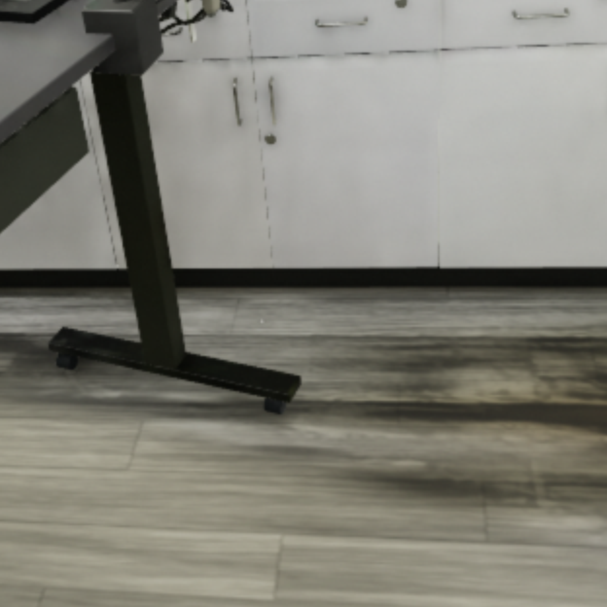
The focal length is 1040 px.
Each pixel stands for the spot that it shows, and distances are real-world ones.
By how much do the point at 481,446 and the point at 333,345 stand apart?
458 mm

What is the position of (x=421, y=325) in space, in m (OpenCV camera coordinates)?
(0.280, 0.052, 2.517)

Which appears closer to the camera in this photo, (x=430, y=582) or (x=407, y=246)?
(x=430, y=582)

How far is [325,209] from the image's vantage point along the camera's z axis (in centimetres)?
244.1

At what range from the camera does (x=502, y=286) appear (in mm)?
2621

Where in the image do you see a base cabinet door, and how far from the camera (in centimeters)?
(528, 109), 225.0 centimeters

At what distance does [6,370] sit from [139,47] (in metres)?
1.312

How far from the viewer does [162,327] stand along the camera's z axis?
2.246 metres

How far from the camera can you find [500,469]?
2130 millimetres

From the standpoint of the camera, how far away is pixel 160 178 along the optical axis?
2427 millimetres

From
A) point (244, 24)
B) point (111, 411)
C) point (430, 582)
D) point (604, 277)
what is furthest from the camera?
point (604, 277)

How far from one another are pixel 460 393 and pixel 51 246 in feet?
3.497

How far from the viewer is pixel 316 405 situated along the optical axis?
231.3 centimetres

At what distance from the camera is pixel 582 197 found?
2366mm

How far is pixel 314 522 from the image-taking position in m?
2.046

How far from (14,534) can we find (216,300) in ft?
2.736

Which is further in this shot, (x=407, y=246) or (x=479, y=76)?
(x=407, y=246)

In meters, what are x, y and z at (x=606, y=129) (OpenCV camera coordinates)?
(0.648, -0.376, 2.263)
